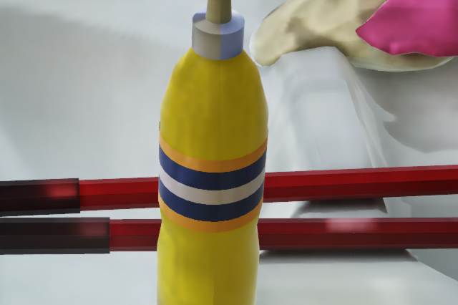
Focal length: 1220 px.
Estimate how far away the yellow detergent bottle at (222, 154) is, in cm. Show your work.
True span ≈ 6.1 cm
Edge pixels: (158, 154), (266, 155)
Span in the image = √((266 - 158)² + (155 - 154)²) = 108 px
Depth = focal length × true span / span in the image = 1220 × 6.1 / 108 = 68.9 cm
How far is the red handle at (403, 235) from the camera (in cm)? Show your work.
True span ≈ 2.2 cm
Edge pixels: (403, 217), (403, 249)
Span in the image = 249 - 217 = 32 px
Depth = focal length × true span / span in the image = 1220 × 2.2 / 32 = 83.9 cm
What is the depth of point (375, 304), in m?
0.814
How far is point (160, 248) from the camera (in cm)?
73.6
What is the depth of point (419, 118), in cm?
110.0
